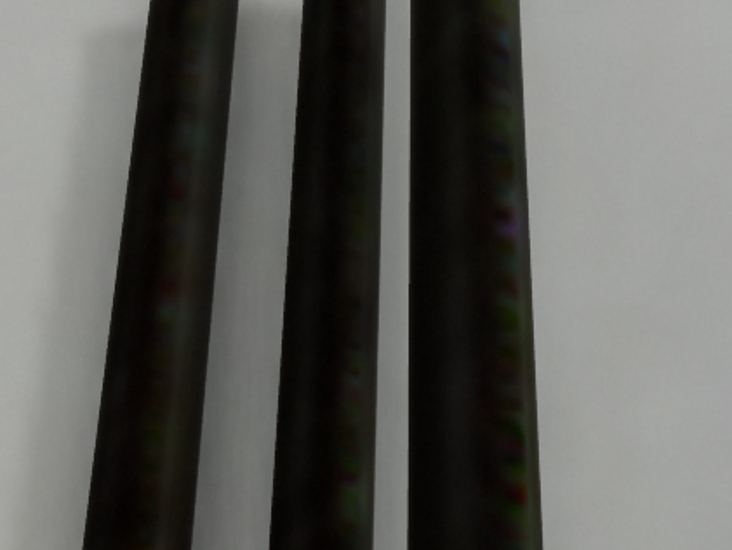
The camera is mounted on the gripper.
* **the point at <411, 526> depth:** 12.0 centimeters.
* **depth of the point at <193, 54>:** 18.5 centimeters.
* **the black pole at <492, 456> depth from viewpoint:** 11.7 centimeters.
* **3D dist the black pole at <492, 456> to the point at <195, 423>:** 6.2 centimeters.
* **the point at <195, 423> range from camera:** 16.0 centimeters.
* **the point at <369, 451> depth value:** 15.4 centimeters.
* **true distance the point at <193, 54> to the point at <411, 526>:** 10.6 centimeters.
